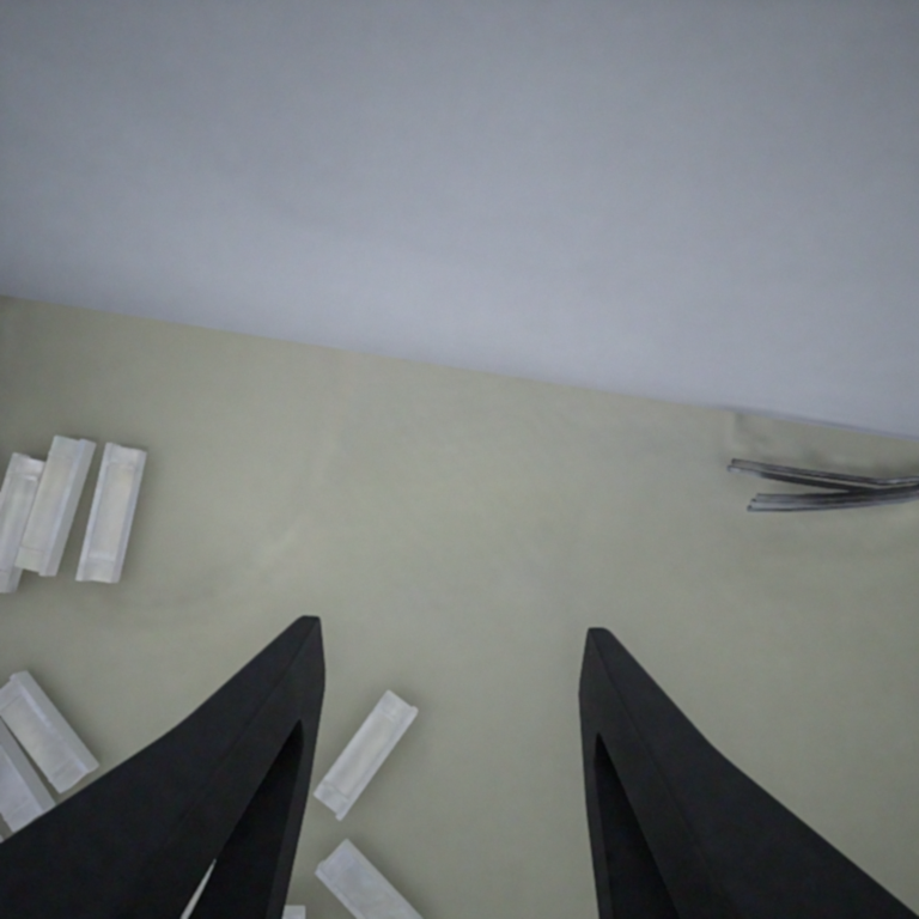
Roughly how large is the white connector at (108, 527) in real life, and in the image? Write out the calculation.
True size ≈ 3.0 cm
Edge pixels: (97, 580), (126, 447)
Apparent size = √((126 - 97)² + (580 - 447)²) = 136 px
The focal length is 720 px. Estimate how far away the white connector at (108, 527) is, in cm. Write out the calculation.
Distance = focal length × true size / apparent size = 720 × 3.0 / 136 = 15.9 cm
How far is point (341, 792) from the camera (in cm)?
15.2
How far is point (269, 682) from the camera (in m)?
0.084
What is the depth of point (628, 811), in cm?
9.3
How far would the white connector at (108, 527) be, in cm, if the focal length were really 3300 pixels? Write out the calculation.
Distance = focal length × true size / apparent size = 3300 × 3.0 / 136 = 72.8 cm
